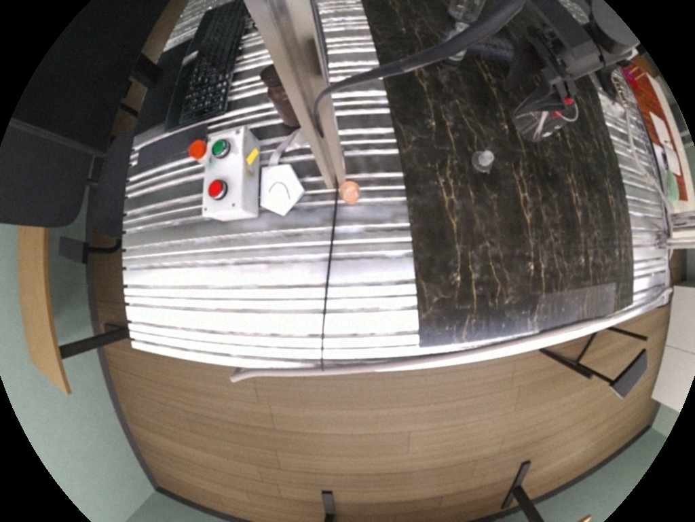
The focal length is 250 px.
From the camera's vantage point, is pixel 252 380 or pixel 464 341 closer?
pixel 464 341

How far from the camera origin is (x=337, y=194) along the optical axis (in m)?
0.359

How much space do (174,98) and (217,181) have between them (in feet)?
1.054

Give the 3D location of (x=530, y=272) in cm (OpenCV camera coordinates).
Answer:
(31.5, 2.0, 35.5)

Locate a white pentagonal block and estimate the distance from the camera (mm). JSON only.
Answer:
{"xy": [282, 187], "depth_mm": 363}

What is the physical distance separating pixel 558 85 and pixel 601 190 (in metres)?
0.385

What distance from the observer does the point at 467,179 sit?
0.361 meters

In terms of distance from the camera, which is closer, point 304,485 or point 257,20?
point 257,20

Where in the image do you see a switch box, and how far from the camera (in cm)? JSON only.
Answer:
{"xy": [235, 202], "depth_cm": 32.1}

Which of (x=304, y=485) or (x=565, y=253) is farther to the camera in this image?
(x=304, y=485)

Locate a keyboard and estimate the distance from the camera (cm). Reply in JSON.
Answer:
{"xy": [211, 86], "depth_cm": 36.8}

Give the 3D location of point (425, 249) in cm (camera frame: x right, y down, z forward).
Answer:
(11.8, -1.8, 36.7)

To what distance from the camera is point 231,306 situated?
389 mm

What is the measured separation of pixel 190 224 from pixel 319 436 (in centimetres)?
128.1

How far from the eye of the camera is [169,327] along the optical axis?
0.412 metres

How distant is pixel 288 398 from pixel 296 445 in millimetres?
341

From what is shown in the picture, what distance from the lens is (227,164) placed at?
0.322 meters

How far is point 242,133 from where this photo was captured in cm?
32.0

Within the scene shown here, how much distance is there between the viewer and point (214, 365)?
1.179 meters

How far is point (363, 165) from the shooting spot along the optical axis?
0.372 metres
